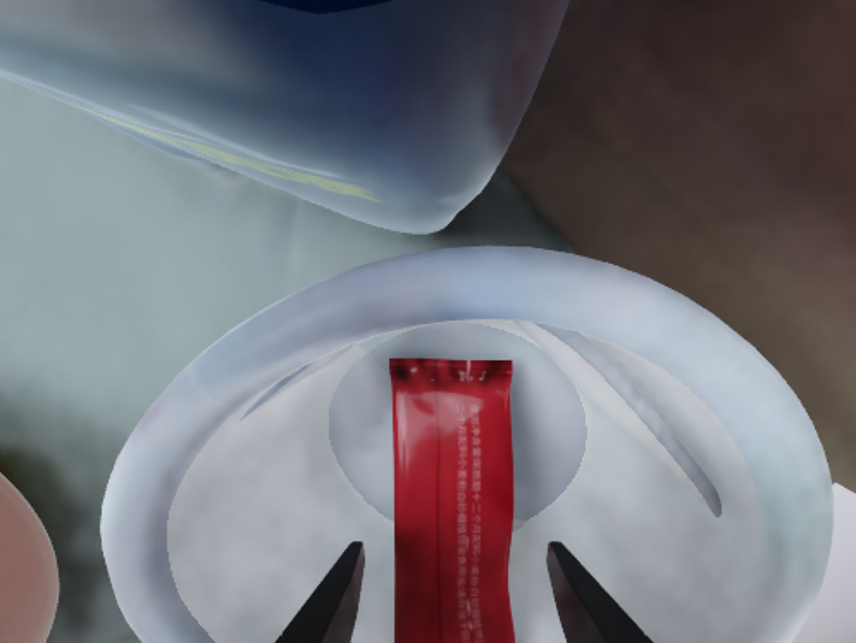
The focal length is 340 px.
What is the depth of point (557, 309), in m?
0.061
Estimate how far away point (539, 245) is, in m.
0.140
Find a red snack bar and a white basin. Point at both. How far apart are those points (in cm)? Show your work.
Red snack bar: pixel (460, 511), depth ≈ 12.4 cm
White basin: pixel (584, 350), depth ≈ 8.8 cm
Difference in the image plane ≈ 6.7 cm
Depth difference = 12.4 − 8.8 = 3.6 cm
Straight-line distance = √(difference in the image plane² + depth difference²) = √(6.7² + 3.6²) = 7.6 cm
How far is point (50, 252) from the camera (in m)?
0.141
